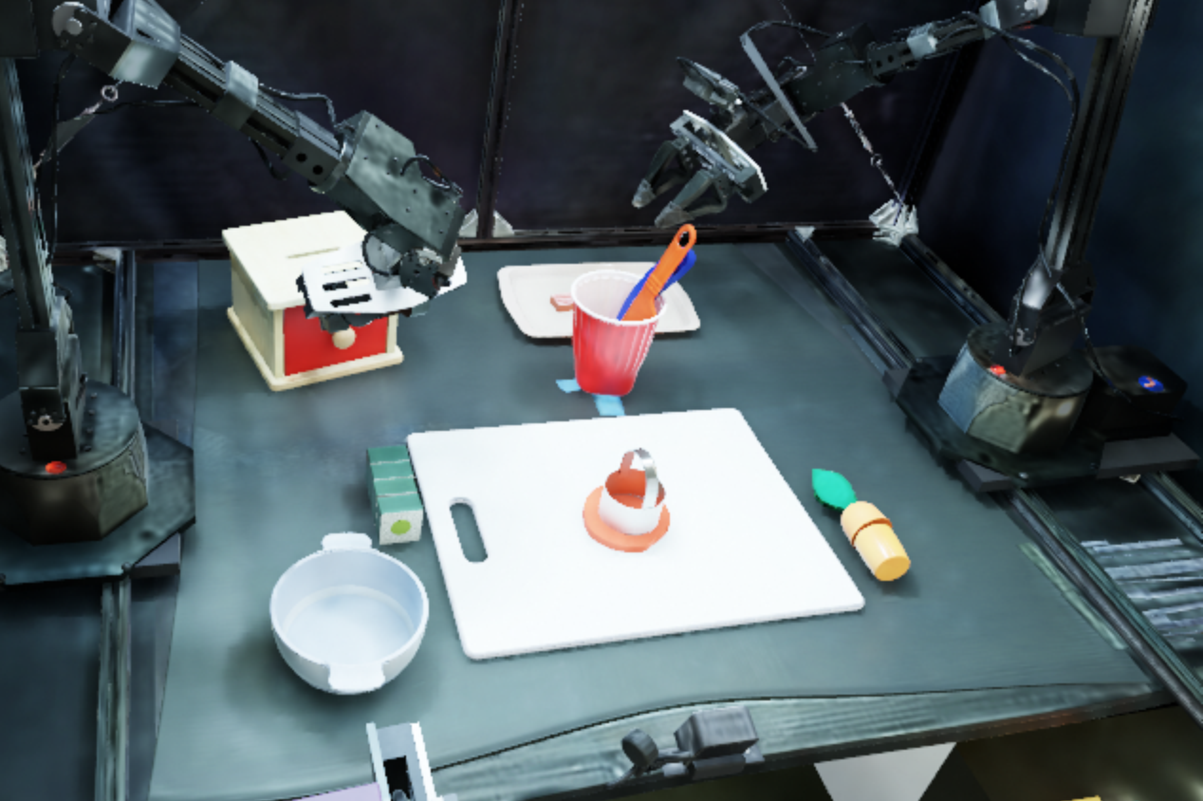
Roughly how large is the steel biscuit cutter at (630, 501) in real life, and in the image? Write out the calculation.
Actual size ≈ 8.0 cm
Opposite edges: (621, 533), (646, 451)
Size in pixels = √((646 - 621)² + (533 - 451)²) = 86 px
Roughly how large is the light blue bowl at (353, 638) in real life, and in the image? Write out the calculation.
Actual size ≈ 12.3 cm
Opposite edges: (294, 670), (402, 562)
Size in pixels = √((402 - 294)² + (670 - 562)²) = 153 px
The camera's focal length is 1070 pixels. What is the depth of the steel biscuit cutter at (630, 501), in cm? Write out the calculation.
Distance from the camera = focal length · actual size / size in pixels = 1070 · 8.0 / 86 = 99.5 cm
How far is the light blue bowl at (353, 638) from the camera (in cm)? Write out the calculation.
Distance from the camera = focal length · actual size / size in pixels = 1070 · 12.3 / 153 = 86.0 cm
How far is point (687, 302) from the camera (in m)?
1.297
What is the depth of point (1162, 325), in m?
1.193
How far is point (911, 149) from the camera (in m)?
1.453
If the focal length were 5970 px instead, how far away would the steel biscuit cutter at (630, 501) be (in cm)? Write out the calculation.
Distance from the camera = focal length · actual size / size in pixels = 5970 · 8.0 / 86 = 555.3 cm
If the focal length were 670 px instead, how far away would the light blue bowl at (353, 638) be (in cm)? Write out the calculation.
Distance from the camera = focal length · actual size / size in pixels = 670 · 12.3 / 153 = 53.9 cm
